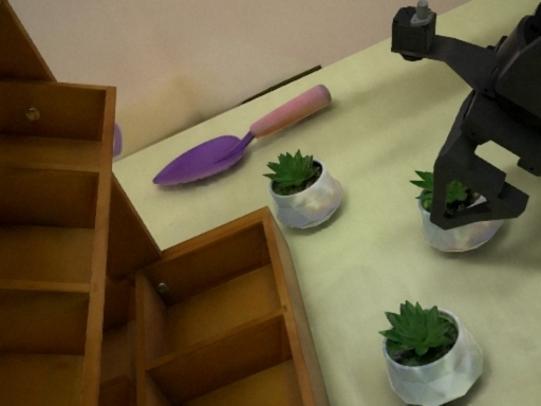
Question: Is the purple trowel near column 310, row 102 less than 2 m away from where the picture was taken?
(a) No (b) Yes
Answer: (b)

Question: Depth estimate for the succulent near column 309, row 204, please.
(a) 2.04 m (b) 0.81 m (c) 0.51 m (d) 1.28 m
Answer: (b)

Question: Looking at this photo, is the surface at column 106, row 125 or the surface at column 441, row 95 farther from where the picture was taken?
(a) the surface at column 441, row 95 (b) the surface at column 106, row 125
Answer: (a)

Question: Could you figure out which of the surface at column 280, row 103 and the surface at column 222, row 351 is farther away?
(a) the surface at column 222, row 351 (b) the surface at column 280, row 103
Answer: (b)

Question: 0.3 m: is the surface at column 84, row 306 farther than that from the camera?
(a) Yes (b) No
Answer: (a)

Question: The surface at column 98, row 272 is how far from the camera?
(a) 0.50 m (b) 0.31 m
Answer: (a)

Question: Estimate depth: the surface at column 460, row 300.
(a) 0.19 m (b) 0.36 m (c) 0.68 m (d) 1.30 m
Answer: (c)

Question: What distance separates the purple trowel near column 310, row 102 from the surface at column 280, row 103?
(a) 0.08 m (b) 0.12 m (c) 0.20 m
Answer: (a)

